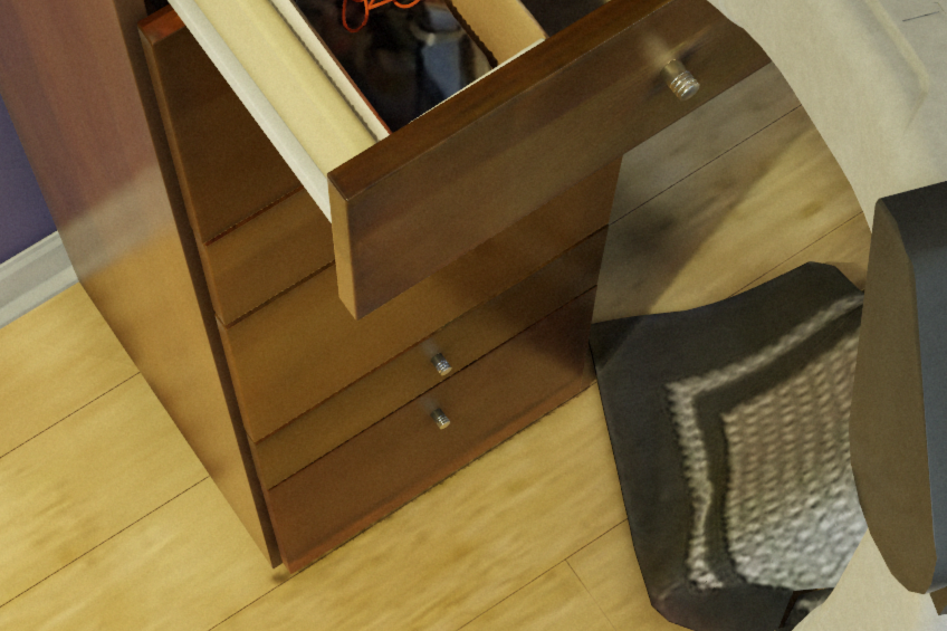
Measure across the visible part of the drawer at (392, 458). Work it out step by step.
Real size ≈ 35.2 cm
Endpoints: (273, 528), (587, 345)
Size in the image = √((587 − 273)² + (528 − 345)²) = 363 px
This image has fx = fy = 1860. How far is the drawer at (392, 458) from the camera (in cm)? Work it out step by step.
Depth = focal length × real size ÷ size in the image = 1860 × 35.2 ÷ 363 = 180.4 cm
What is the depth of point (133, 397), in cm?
192.1
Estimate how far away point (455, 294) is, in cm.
147.0
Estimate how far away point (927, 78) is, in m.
0.531
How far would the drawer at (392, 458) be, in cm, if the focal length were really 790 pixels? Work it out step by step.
Depth = focal length × real size ÷ size in the image = 790 × 35.2 ÷ 363 = 76.6 cm
